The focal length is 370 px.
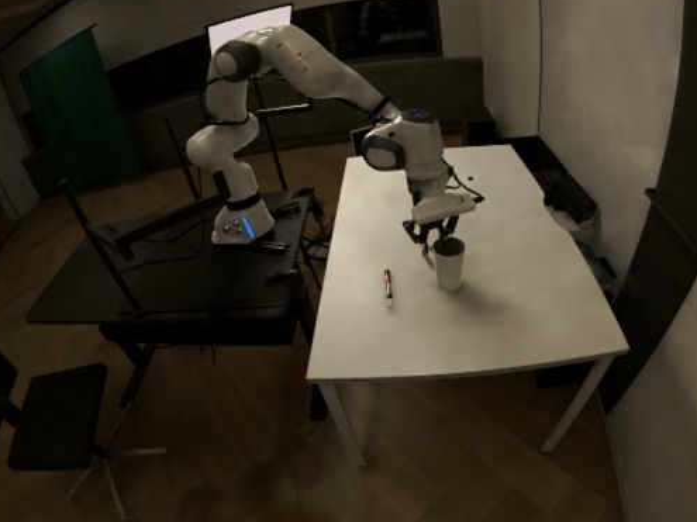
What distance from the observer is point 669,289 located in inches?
33.13

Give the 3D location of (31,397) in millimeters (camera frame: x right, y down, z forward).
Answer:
(-1360, 598, 1127)

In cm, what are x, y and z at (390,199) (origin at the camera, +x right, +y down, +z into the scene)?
(16.0, -23.4, 139.5)

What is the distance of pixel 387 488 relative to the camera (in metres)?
1.230

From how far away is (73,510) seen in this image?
1.170 meters

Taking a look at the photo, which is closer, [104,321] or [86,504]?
[104,321]

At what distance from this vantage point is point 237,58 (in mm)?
699

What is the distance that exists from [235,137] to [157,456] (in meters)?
1.451

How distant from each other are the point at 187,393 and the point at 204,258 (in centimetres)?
89.4

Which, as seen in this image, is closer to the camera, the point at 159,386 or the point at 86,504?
the point at 86,504

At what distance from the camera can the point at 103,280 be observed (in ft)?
4.064

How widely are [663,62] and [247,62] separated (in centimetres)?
114.6

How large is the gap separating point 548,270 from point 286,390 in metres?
1.237

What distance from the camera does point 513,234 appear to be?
111.8 centimetres

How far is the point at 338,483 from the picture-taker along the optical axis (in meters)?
1.276

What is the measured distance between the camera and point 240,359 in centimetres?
182.8

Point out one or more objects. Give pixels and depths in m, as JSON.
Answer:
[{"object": "white mug", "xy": [441, 265], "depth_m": 0.927}]

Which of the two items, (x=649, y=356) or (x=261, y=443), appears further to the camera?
(x=261, y=443)
